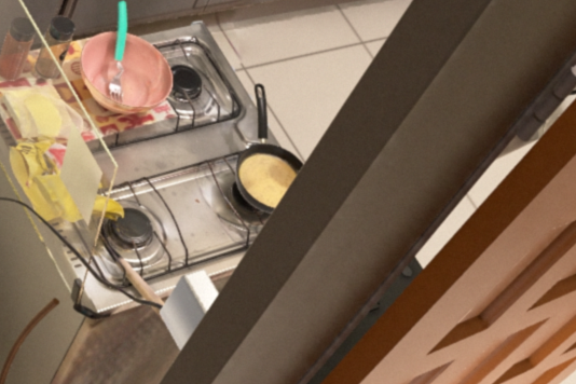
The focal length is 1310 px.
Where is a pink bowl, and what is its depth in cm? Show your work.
Location: (151, 69)
Edges: (90, 38), (157, 105)
Size in the image = sqrt((157 - 90)**2 + (105 - 38)**2) = 95 px
Actual size ~ 16.4 cm
Distance from the camera = focal length * actual size / size in the image = 1310 * 16.4 / 95 = 226.1 cm
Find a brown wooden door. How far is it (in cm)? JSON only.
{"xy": [568, 232], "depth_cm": 131.6}
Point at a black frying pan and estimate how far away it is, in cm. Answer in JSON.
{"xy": [285, 155], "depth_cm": 229.0}
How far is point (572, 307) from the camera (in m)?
1.648
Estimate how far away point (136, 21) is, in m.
3.257
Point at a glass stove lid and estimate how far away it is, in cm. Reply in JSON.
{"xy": [50, 173], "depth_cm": 189.5}
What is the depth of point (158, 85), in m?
2.233
